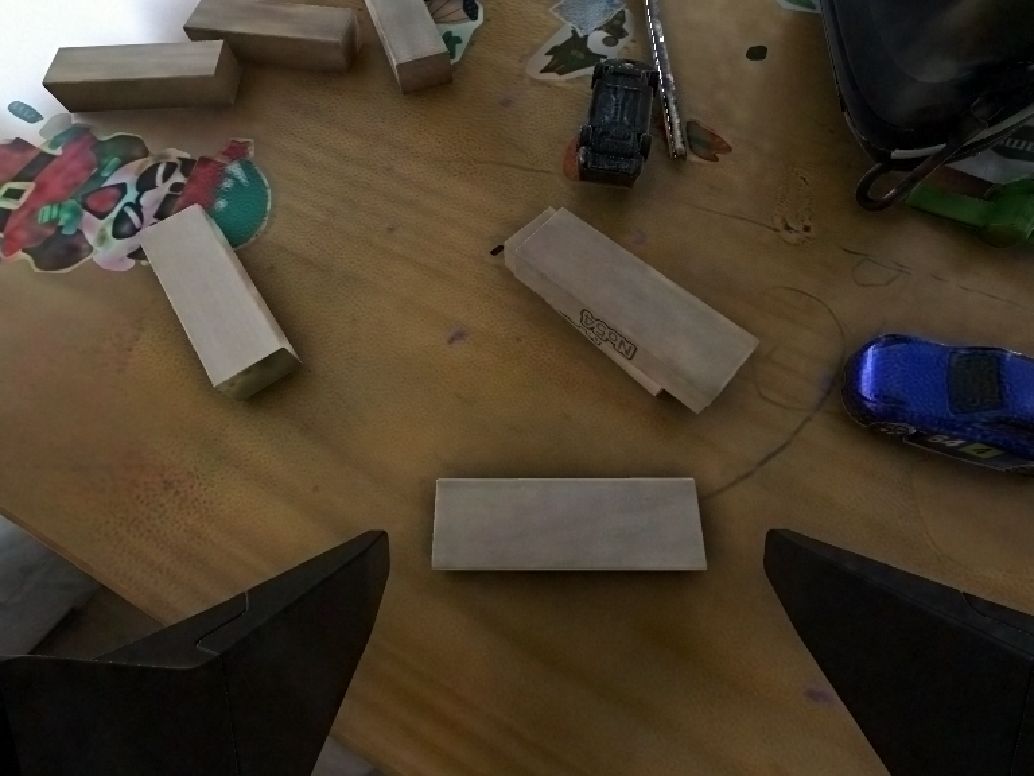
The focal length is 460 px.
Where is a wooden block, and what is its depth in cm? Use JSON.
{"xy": [465, 513], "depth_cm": 13.2}
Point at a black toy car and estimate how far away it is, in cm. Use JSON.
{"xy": [622, 144], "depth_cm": 17.4}
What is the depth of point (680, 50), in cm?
22.4
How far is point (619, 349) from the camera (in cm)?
14.5
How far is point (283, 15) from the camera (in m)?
0.216
